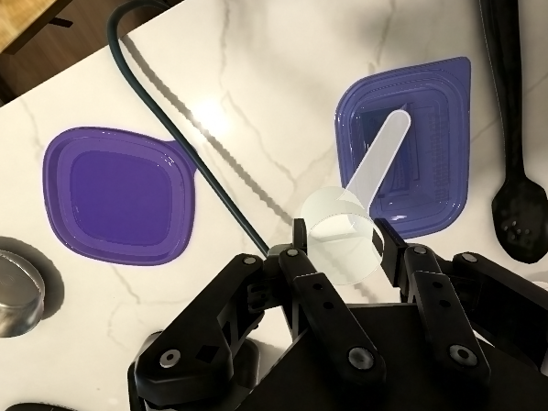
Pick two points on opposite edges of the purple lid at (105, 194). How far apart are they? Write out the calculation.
Real size ~ 17.1 cm
Endpoints: (43, 188), (195, 205)
Size in pixels = sqrt((195 - 43)**2 + (205 - 188)**2) = 153 px
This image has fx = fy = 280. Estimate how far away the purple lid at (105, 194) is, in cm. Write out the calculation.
Distance = focal length * real size / size in pixels = 280 * 17.1 / 153 = 31.3 cm
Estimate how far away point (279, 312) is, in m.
0.39
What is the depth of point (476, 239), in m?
0.36
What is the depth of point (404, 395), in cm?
6.4
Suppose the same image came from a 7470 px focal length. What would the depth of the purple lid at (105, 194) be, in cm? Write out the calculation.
Distance = focal length * real size / size in pixels = 7470 * 17.1 / 153 = 834.9 cm
